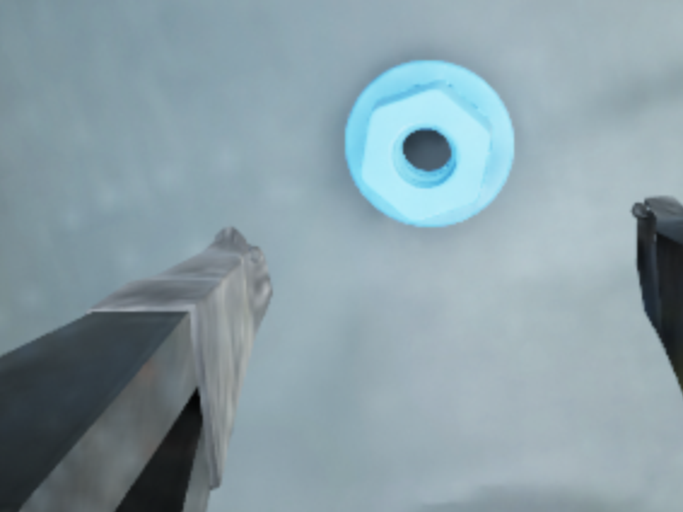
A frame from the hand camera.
### What depth would a depth sensor at the camera report for the blue toy at pixel (384,112)? (Unit: centimeters)
21.9 cm.

### Report the depth value at the surface at (90,455). (Unit: centimeters)
9.2 cm.

### Based on this photo, what's the distance between the blue toy at pixel (384,112) and the surface at (483,254)? (Unit: centimeters)
4.0 cm.

### The surface at (527,39): more than 10 cm from the lens or not? Return a boolean.
True

### Checking: how far is the surface at (95,175) from my camera right now? (Unit: centimeters)
24.7 cm.

### Quick check: how far is the surface at (285,387) from the surface at (527,39)? (Unit: centimeters)
9.3 cm.

### how far between the surface at (90,455) and the surface at (114,54)
(Unit: centimeters)
16.0 cm.

### How far is the surface at (433,39) to the surface at (95,175)? (Unit: centimeters)
7.8 cm.

